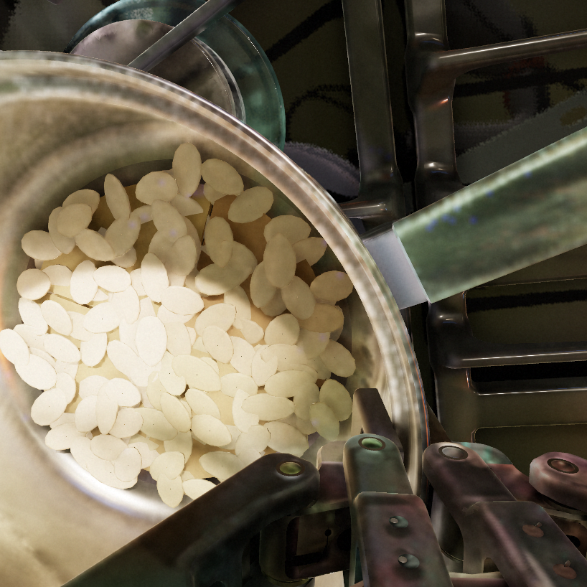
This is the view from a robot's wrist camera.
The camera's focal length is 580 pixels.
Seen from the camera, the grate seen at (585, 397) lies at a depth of 252 mm.
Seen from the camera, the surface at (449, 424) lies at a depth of 264 mm.
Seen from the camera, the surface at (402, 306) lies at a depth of 136 mm.
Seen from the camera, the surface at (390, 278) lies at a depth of 135 mm.
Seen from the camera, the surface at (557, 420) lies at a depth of 256 mm.
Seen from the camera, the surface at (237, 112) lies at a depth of 261 mm.
